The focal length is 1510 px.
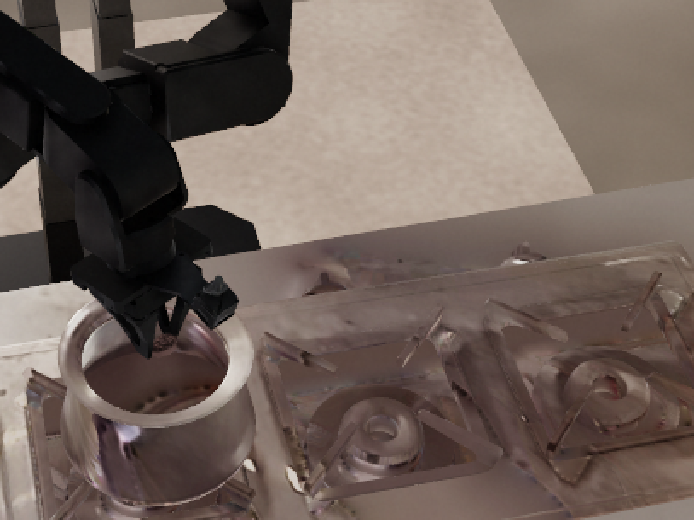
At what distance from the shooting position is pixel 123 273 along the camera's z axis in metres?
1.186

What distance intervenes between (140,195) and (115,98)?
85 millimetres

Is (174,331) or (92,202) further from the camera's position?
(174,331)

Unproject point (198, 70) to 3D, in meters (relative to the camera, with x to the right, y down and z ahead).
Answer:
(-0.158, -0.202, 1.601)

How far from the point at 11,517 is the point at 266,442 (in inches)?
9.74

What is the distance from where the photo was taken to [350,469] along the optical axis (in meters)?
1.446

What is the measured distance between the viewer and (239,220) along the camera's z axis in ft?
8.630

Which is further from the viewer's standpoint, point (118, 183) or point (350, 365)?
point (350, 365)

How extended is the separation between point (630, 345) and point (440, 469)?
0.980 feet

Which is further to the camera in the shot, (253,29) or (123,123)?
(253,29)

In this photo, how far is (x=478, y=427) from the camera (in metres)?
1.448

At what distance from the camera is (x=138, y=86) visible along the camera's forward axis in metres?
1.589

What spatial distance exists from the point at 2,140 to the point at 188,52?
0.236 metres

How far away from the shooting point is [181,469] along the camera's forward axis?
50.67 inches

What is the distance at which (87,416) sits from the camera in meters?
1.279

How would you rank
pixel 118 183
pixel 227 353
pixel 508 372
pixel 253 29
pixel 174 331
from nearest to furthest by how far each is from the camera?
pixel 118 183 → pixel 174 331 → pixel 227 353 → pixel 508 372 → pixel 253 29

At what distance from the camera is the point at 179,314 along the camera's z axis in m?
1.244

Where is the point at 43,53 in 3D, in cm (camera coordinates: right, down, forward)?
(-23.6, -16.1, 115.9)

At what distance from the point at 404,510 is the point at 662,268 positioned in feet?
1.389

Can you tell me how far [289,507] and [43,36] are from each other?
791 millimetres

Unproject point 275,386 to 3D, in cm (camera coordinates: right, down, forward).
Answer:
(-7.0, 12.3, 146.5)

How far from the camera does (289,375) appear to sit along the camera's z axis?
1.541 metres

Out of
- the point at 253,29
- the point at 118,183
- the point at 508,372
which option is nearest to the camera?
the point at 118,183
